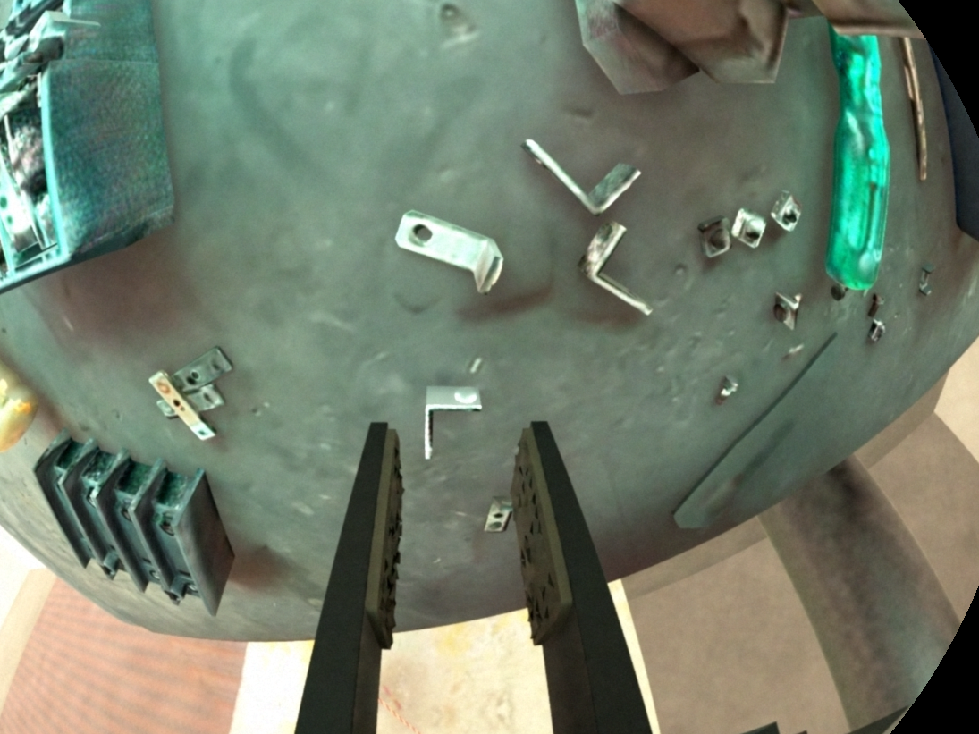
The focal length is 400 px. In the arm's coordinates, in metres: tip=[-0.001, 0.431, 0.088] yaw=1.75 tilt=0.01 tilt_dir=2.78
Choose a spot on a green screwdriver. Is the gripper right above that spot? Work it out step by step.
Green screwdriver: at (848, 267)
Spot straight below the gripper: (454, 403)
Offset right in the image ≈ 0.118 m
Offset up in the image ≈ 0.060 m
Image right, in the arm's axes = (cos(yaw), sin(yaw)) = (cos(1.75), sin(1.75)) = (-0.178, 0.984)
Image up, in the arm's axes = (-sin(yaw), cos(yaw)) = (-0.984, -0.178)
Move = offset right × image right + offset up × image up = 0.118 × (-0.178, 0.984) + 0.060 × (-0.984, -0.178) = (-0.080, 0.105) m
Target = tip + move = (-0.001, 0.431) + (-0.080, 0.105) = (-0.081, 0.536) m
Length of the move = √((-0.080)² + 0.105²) = 0.132 m
Lined up (within 0.02 m)? 0.132 ≥ 0.02, so no
